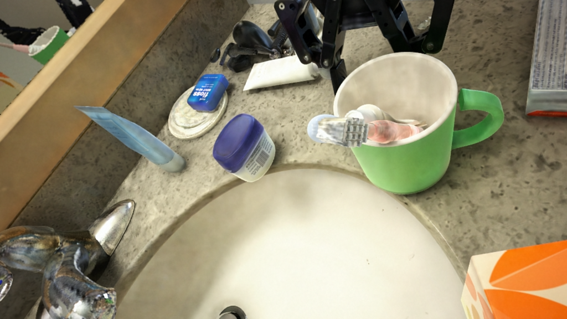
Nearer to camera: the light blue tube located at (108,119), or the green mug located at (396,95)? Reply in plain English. Weighing the light blue tube located at (108,119) against the green mug located at (396,95) for camera distance, the nearer is the green mug.
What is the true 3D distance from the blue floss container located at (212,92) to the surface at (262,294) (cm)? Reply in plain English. The distance of the blue floss container located at (212,92) from the surface at (262,294) is about 27.0 centimetres.
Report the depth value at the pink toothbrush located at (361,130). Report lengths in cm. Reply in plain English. From the viewpoint of this photo, the pink toothbrush located at (361,130) is 12.4 centimetres away.
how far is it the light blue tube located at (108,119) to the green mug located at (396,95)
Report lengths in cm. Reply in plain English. The vector from the light blue tube located at (108,119) to the green mug located at (396,95) has a length of 26.5 centimetres.
